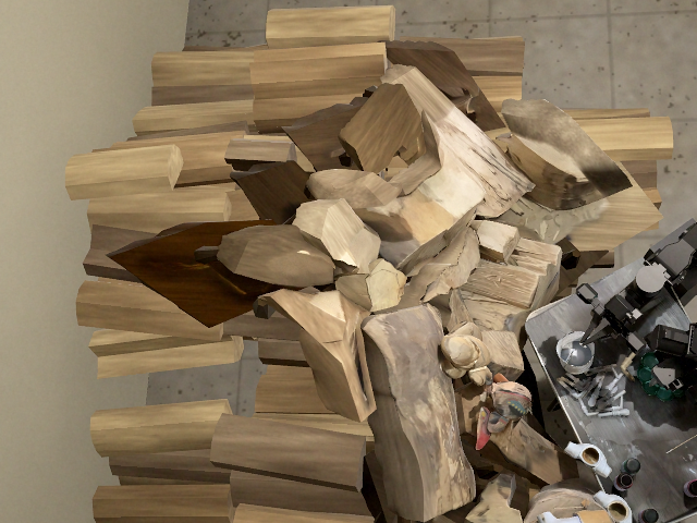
Q1. What's the range from the camera to the split wood log @ 591,172 in m? A rough figure will do.
A1. 2.3 metres

Q2. What's the range from the camera to the wood wedge @ 323,331 in m? A rough figure will do.
A2. 2.0 metres

Q3. What's the range from the camera to the long log @ 429,473 in m? A rough figure will do.
A3. 2.0 metres

Q4. What's the range from the camera to the pale wood block @ 328,220 in m? A rough figure will do.
A4. 2.1 metres

Q5. What's the range from the camera to the spot at 276,314 in m? A rough figure will do.
A5. 2.2 metres

